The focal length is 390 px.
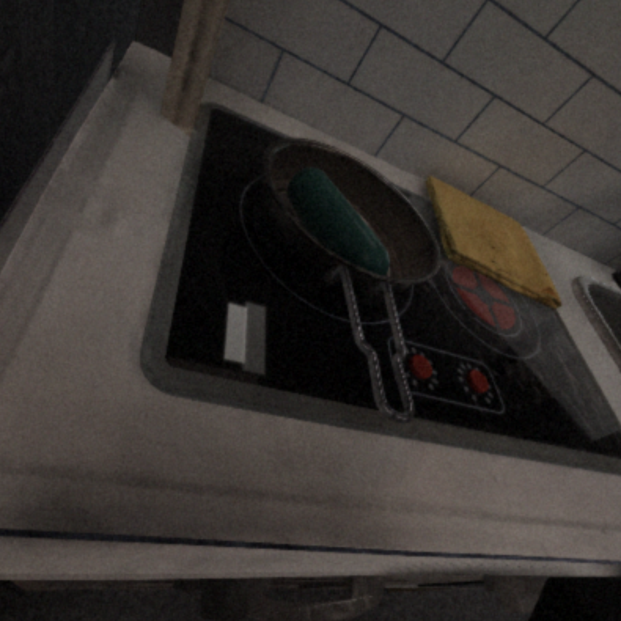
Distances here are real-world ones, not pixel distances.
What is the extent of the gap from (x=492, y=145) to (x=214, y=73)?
21.8 cm

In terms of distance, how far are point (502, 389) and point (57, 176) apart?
23.3 cm

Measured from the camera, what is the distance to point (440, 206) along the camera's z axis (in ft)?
0.966

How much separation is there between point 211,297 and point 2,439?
0.080 metres

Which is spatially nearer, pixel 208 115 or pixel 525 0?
pixel 208 115

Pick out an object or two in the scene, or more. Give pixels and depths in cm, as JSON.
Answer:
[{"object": "silver metal pot", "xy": [387, 200], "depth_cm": 22.7}, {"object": "yellow cloth", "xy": [492, 253], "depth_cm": 28.8}]

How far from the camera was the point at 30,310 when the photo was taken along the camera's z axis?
4.57 inches

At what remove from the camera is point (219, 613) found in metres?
0.135

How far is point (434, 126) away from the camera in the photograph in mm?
306

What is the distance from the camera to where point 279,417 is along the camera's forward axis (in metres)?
0.140

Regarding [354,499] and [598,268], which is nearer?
[354,499]

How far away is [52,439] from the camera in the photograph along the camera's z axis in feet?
0.327

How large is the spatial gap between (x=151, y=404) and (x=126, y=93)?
0.180 meters

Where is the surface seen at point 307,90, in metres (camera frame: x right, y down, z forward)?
(-0.004, -0.153, 0.275)

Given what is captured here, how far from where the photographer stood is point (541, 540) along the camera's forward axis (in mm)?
171

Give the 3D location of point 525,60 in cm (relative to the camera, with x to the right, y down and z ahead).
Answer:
(14.0, -16.5, 27.6)

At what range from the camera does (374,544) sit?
131 mm

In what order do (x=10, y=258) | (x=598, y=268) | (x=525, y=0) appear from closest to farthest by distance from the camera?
(x=10, y=258), (x=525, y=0), (x=598, y=268)
